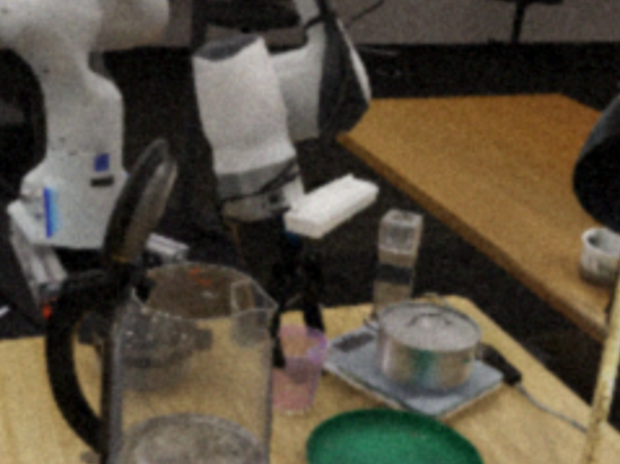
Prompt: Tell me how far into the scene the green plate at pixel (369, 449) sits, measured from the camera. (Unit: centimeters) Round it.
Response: 104 cm.

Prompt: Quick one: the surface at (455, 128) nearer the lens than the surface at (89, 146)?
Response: Nope.

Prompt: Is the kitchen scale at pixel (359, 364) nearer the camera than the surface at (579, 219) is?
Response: Yep.

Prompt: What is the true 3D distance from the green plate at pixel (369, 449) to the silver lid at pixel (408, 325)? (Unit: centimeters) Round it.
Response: 17 cm.

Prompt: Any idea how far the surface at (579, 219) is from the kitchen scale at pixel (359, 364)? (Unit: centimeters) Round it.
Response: 98 cm.

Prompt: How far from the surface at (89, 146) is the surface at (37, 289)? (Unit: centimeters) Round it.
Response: 22 cm.

